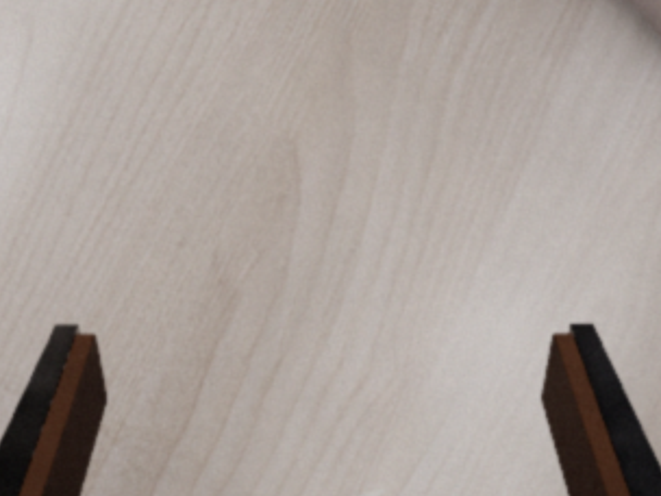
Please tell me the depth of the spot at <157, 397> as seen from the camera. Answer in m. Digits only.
0.304

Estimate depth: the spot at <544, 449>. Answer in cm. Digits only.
31.8

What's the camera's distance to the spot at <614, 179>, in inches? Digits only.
12.9

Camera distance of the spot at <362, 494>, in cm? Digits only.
30.9

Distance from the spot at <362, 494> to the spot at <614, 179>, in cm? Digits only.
14.5

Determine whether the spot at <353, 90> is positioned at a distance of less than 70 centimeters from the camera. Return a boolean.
True

